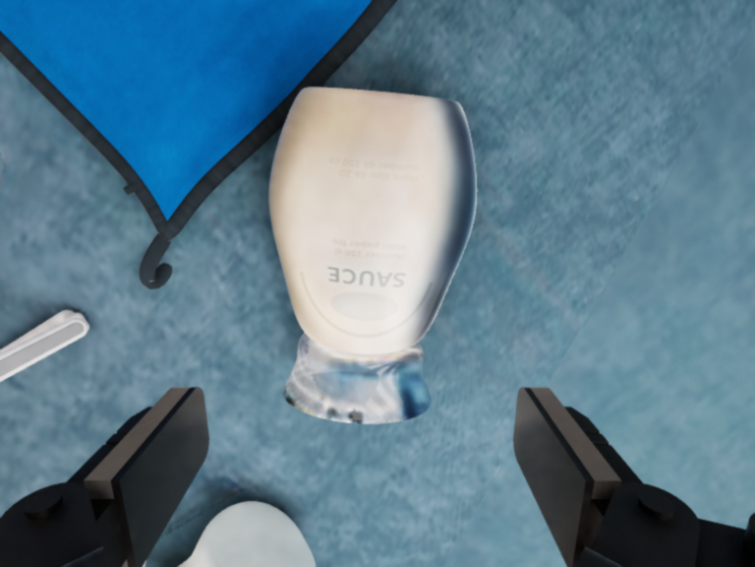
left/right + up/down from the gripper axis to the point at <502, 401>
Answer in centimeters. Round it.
8 cm to the right, then 7 cm down
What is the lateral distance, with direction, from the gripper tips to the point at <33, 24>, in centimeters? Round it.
15 cm to the left
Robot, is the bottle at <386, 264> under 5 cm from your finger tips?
nope
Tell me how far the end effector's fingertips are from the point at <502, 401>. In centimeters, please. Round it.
about 16 cm
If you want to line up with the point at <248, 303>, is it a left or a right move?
left
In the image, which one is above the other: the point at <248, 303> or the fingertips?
the point at <248, 303>
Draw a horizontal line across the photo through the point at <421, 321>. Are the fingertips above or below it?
below
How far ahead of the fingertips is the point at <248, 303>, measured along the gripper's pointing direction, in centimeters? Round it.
about 12 cm
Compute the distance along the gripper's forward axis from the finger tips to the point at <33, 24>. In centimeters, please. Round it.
about 11 cm
